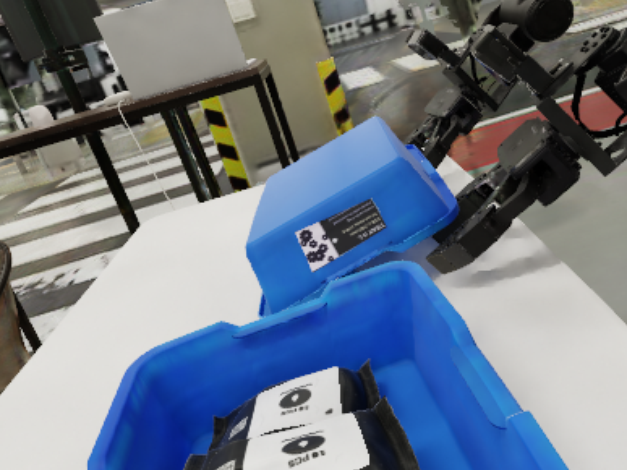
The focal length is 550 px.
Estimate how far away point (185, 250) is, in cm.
87.1
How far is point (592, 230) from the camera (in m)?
2.134
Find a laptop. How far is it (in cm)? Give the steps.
Location: (190, 52)
Opposite edges: (113, 59), (233, 24)
Apparent size = √((233 − 113)² + (59 − 24)²) = 125 px
Real size ≈ 35.0 cm
Depth = focal length × real size ÷ apparent size = 550 × 35.0 ÷ 125 = 154.0 cm
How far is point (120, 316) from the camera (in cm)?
70.0
